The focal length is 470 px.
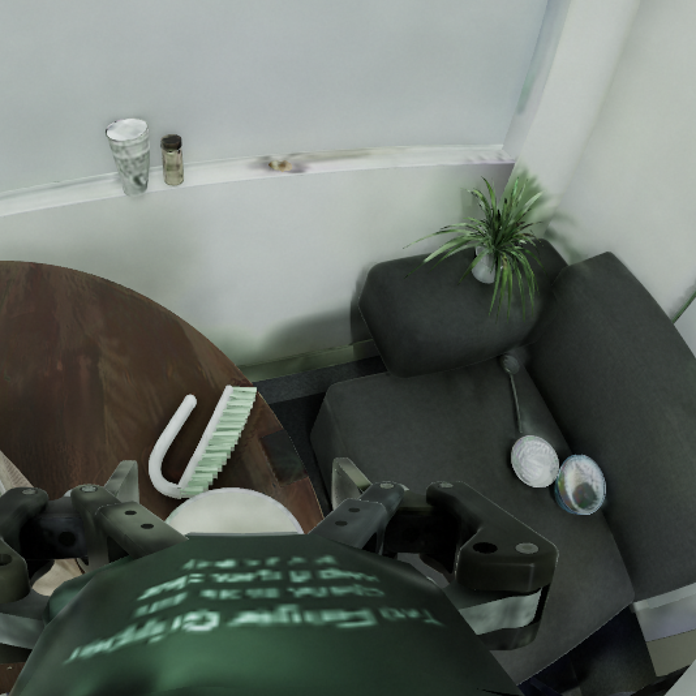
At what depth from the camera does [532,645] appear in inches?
38.40

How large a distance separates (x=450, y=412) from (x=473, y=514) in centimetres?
124.6

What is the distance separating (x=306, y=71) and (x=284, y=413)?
1119 mm

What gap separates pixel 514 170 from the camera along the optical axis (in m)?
1.313

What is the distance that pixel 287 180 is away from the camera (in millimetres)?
1021

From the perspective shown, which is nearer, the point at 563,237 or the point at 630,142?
the point at 630,142

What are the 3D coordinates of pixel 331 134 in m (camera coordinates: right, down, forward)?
(-0.022, -0.500, 1.038)

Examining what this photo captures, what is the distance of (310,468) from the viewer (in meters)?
1.531

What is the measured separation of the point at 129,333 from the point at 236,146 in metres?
0.675

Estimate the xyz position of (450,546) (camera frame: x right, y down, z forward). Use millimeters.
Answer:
(35, 62, 139)

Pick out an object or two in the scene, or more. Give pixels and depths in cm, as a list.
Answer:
- small plant [495,223]: 120.2 cm
- green scrub brush [215,443]: 38.1 cm

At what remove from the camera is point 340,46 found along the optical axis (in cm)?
85.6

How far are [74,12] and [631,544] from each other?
182.0 cm

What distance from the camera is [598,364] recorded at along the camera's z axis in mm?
1206

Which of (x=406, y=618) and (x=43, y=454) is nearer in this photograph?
(x=406, y=618)

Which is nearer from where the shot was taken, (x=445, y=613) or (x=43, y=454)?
(x=445, y=613)

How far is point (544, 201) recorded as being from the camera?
150.6 centimetres

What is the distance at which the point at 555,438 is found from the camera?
1.356 m
